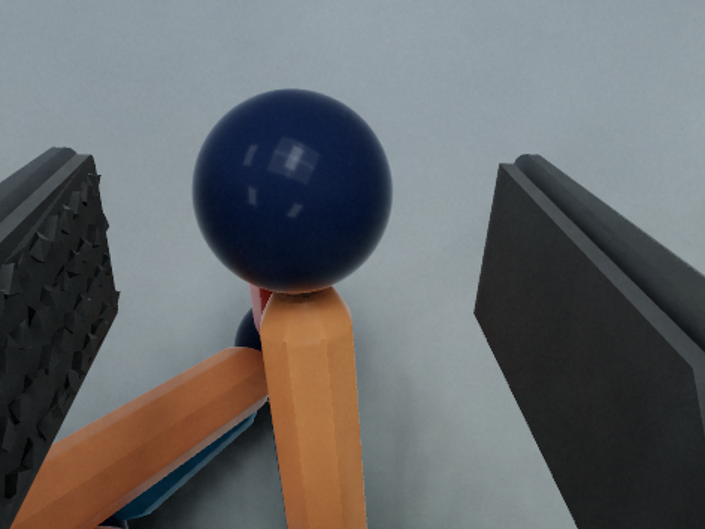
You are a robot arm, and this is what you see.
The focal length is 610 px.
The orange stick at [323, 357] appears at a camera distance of 10.8 cm.
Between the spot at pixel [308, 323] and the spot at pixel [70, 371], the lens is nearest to the spot at pixel [70, 371].
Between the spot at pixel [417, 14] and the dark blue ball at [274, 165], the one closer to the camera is the dark blue ball at [274, 165].
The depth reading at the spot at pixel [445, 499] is 17.9 cm.
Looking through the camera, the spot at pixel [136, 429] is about 12.4 cm away.
